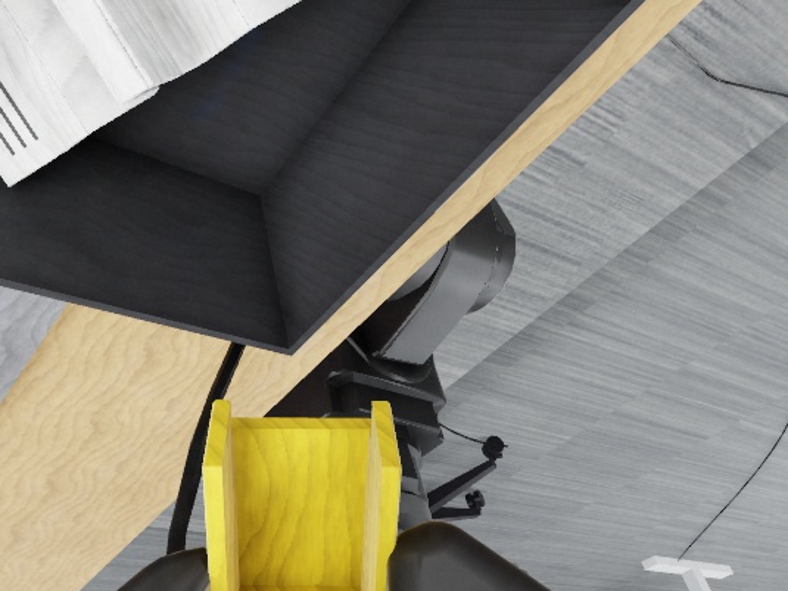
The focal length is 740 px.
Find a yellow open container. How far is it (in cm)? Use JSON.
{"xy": [271, 575], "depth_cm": 14.5}
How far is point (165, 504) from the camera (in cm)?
42.2
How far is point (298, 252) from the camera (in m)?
0.224
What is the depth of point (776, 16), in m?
1.223
